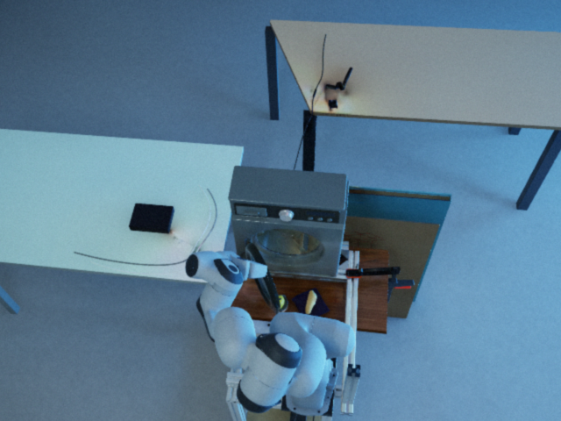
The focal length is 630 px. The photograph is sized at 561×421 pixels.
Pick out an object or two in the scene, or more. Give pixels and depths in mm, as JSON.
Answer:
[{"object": "washing machine door", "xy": [264, 284], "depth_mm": 2257}, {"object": "dark folded cloth", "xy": [302, 297], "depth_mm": 2382}]

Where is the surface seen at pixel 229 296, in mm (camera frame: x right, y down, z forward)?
(-153, 256, 1871)

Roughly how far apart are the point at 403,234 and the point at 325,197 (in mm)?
538

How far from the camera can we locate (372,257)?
2480 millimetres

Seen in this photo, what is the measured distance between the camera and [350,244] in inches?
101.14

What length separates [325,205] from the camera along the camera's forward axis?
2038mm

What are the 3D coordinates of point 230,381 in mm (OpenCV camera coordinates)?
(-176, 596, 2188)

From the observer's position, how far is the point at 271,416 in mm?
2751

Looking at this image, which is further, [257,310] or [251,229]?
[257,310]

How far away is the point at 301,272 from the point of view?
94.59 inches

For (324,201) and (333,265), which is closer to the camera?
(324,201)

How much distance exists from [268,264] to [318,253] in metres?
0.202

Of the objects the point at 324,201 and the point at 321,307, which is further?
the point at 321,307

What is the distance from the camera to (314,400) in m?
2.045

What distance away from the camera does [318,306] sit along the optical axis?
2362 millimetres

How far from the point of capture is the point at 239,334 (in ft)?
5.201

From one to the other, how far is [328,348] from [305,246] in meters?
0.595

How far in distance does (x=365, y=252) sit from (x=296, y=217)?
1.636 feet
